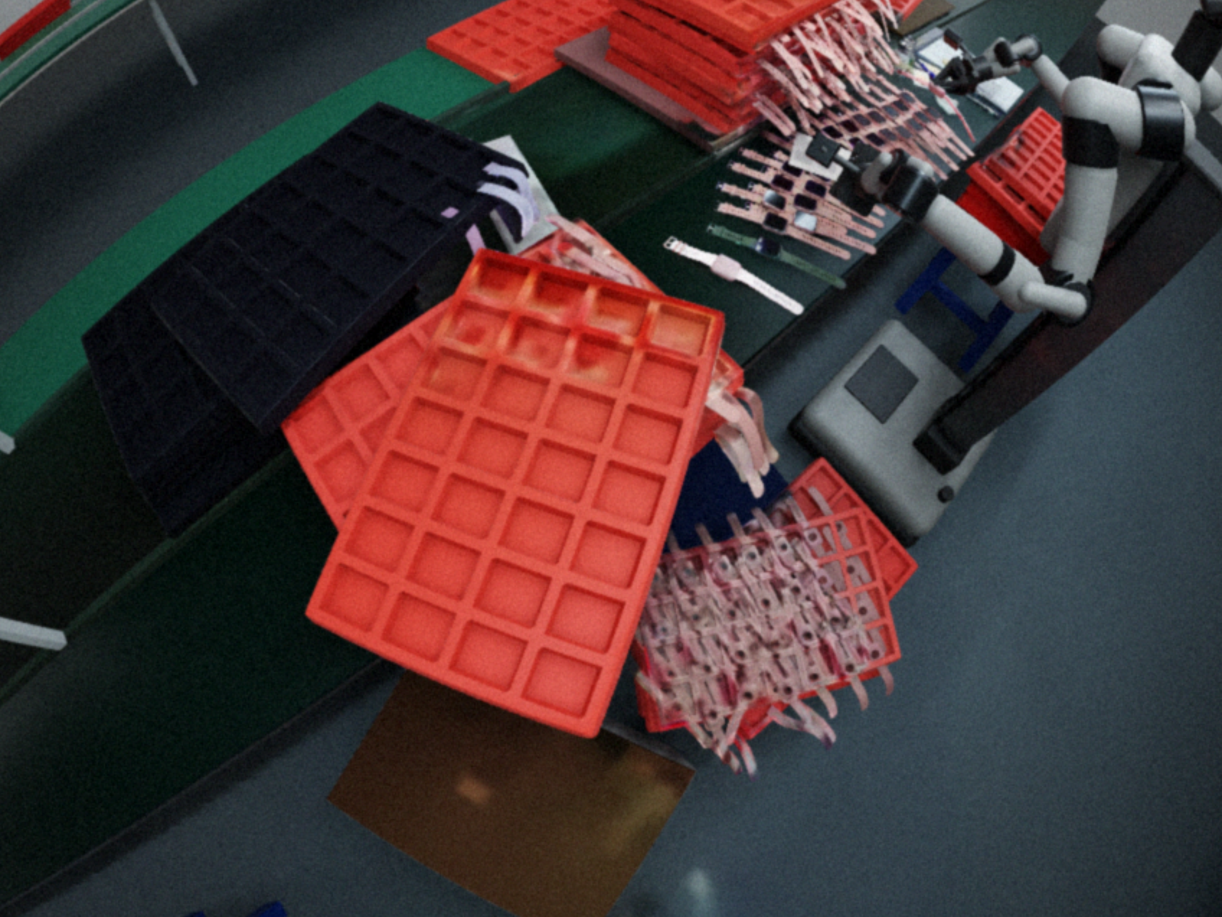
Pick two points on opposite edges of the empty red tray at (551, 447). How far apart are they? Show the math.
True size ≈ 33.0 cm
Opposite edges: (386, 428), (668, 531)
Size in the image = sqrt((668 - 386)^2 + (531 - 428)^2) = 300 px
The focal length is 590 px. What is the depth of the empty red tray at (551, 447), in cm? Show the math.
Depth = focal length * true size / size in the image = 590 * 33.0 / 300 = 64.9 cm
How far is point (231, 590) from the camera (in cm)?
72.2
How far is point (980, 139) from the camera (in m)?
1.063
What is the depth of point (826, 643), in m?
0.973
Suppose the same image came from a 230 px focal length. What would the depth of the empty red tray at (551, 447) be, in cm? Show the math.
Depth = focal length * true size / size in the image = 230 * 33.0 / 300 = 25.3 cm
